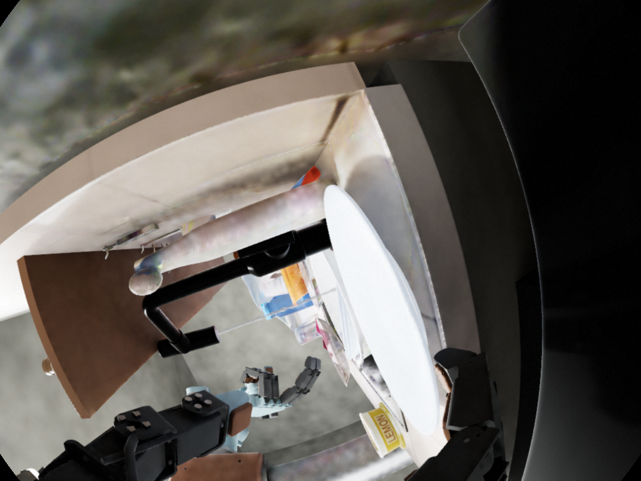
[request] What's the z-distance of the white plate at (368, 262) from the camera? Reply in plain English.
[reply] 0.256 m from the camera.
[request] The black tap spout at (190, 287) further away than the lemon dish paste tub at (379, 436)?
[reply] no
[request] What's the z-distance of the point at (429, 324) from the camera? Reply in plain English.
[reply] About 0.192 m from the camera.
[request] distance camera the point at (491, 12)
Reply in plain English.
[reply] Maybe 0.073 m.
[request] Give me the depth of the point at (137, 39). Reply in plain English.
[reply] I'd estimate 0.075 m.
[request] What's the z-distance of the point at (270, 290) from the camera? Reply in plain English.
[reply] That's 0.993 m.
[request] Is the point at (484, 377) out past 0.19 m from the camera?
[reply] no
